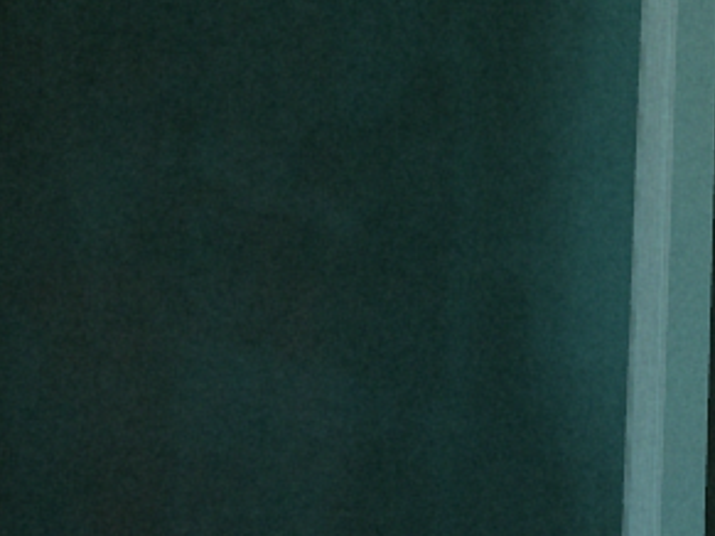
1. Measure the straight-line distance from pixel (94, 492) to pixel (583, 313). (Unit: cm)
4.2 cm
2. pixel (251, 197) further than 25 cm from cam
nope
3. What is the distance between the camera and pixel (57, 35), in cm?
19.3 cm
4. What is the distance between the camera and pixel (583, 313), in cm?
18.1 cm
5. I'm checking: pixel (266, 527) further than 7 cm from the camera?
yep
